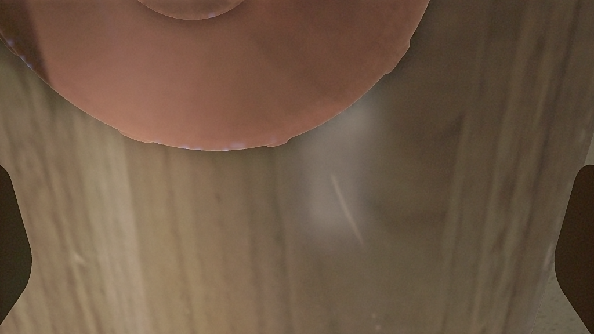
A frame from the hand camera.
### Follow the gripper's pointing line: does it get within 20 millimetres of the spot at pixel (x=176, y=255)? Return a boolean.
false

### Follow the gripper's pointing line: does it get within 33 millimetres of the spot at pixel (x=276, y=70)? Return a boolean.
true

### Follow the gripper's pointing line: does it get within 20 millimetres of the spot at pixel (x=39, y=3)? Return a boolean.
false

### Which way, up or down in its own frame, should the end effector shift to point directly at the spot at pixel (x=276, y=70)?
up

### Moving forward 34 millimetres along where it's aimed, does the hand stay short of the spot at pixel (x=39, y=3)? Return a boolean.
false

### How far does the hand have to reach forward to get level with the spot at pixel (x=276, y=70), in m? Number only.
0.018

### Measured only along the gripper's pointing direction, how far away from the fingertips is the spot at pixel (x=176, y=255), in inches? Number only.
1.4

